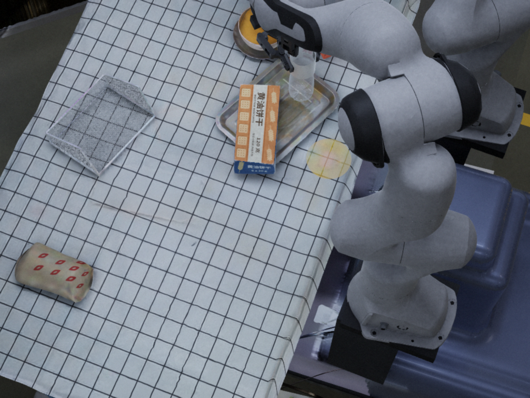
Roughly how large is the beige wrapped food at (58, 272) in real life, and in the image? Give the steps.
True size: about 16.1 cm
Edges: (18, 258), (91, 284)
Apparent size = sqrt((91 - 18)^2 + (284 - 258)^2) = 77 px
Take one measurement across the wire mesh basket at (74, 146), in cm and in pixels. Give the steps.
True size: about 21.7 cm
Edges: (70, 156), (137, 85)
Apparent size = sqrt((137 - 70)^2 + (156 - 85)^2) = 98 px
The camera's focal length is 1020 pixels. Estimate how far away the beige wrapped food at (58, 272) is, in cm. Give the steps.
Depth = focal length * true size / apparent size = 1020 * 16.1 / 77 = 213.3 cm
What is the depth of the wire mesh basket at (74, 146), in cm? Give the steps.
Depth = focal length * true size / apparent size = 1020 * 21.7 / 98 = 225.9 cm
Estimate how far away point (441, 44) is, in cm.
194.3
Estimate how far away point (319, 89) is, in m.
2.315
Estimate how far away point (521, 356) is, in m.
2.430
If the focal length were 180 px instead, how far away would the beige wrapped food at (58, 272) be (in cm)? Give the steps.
Depth = focal length * true size / apparent size = 180 * 16.1 / 77 = 37.6 cm
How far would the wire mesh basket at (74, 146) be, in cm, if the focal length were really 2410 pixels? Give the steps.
Depth = focal length * true size / apparent size = 2410 * 21.7 / 98 = 533.6 cm
